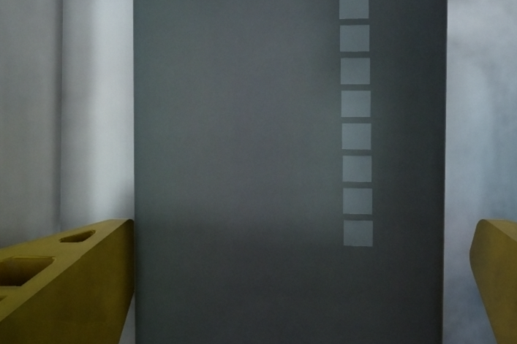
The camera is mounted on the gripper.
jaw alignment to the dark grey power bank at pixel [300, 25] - left by 2 mm / up by 48 mm
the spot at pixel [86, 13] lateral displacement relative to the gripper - left by 63 mm
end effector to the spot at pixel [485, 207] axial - 42 mm
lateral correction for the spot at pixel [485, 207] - right
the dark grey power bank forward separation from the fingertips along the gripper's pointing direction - 14 mm
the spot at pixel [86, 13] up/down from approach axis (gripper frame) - up by 44 mm
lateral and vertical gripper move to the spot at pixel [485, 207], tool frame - right by 68 mm / down by 26 mm
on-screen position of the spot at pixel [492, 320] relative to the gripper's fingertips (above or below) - below
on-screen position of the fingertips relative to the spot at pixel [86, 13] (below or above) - below
